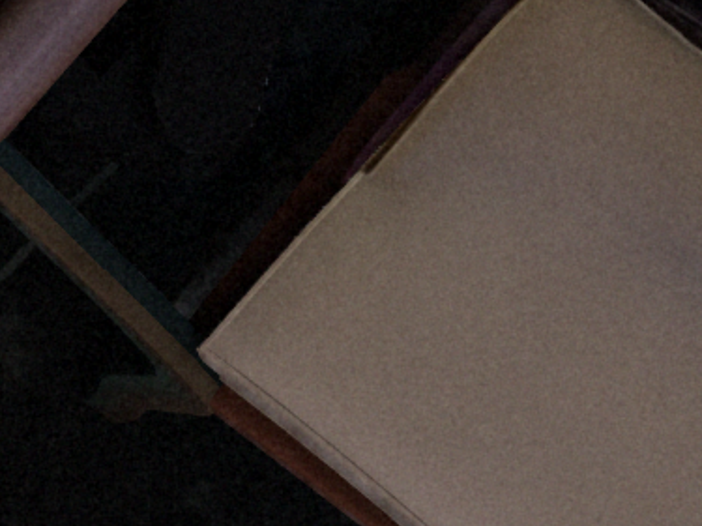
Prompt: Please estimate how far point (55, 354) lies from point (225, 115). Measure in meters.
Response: 0.50

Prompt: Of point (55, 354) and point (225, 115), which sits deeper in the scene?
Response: point (55, 354)

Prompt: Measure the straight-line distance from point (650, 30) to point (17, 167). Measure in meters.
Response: 0.41

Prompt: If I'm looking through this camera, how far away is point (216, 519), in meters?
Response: 2.62

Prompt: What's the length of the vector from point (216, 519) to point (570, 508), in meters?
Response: 0.55

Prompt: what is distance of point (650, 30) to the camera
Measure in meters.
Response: 2.21

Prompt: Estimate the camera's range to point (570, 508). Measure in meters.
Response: 2.12

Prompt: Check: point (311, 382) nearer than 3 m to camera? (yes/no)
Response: Yes.

